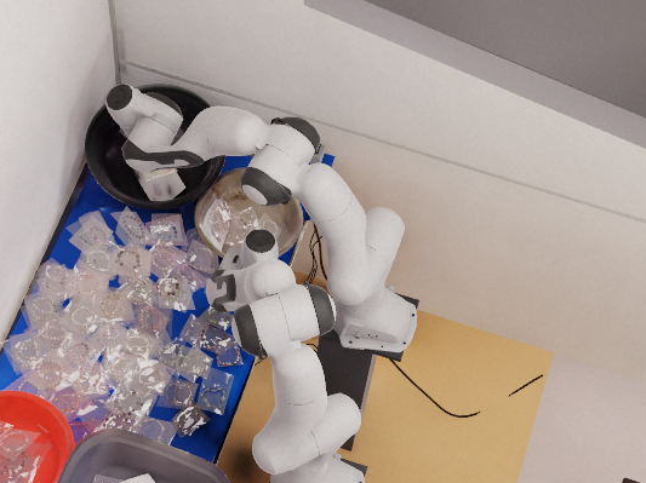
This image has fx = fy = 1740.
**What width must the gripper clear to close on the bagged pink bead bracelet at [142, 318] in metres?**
0.09

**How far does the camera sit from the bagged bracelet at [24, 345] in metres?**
4.23

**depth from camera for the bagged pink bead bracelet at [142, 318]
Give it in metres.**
4.27

